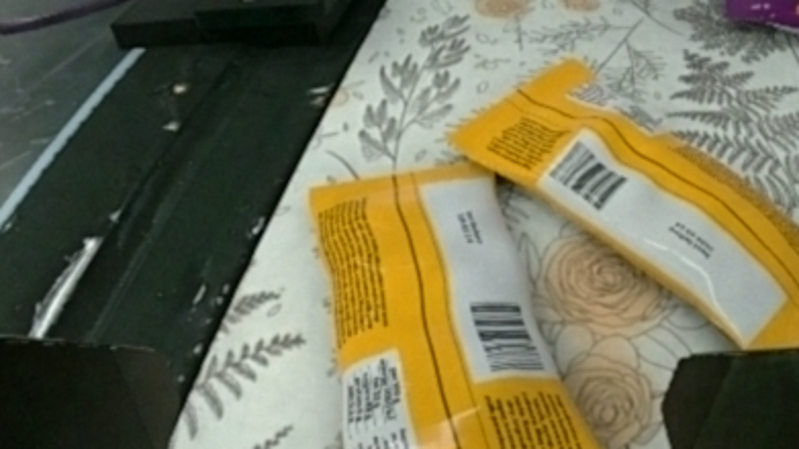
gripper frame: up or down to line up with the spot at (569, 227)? down
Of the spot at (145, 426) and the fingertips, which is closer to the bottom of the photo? the spot at (145, 426)
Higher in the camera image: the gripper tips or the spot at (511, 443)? the gripper tips
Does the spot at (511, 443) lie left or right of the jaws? right
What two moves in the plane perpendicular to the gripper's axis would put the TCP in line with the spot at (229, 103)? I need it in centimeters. left: 8.7, down: 3.0
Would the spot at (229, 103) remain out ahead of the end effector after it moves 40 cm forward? nope
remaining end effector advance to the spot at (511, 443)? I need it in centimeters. 2.6
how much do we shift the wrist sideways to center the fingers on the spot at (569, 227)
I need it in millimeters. right: 47
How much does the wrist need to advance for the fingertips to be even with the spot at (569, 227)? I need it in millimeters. 107
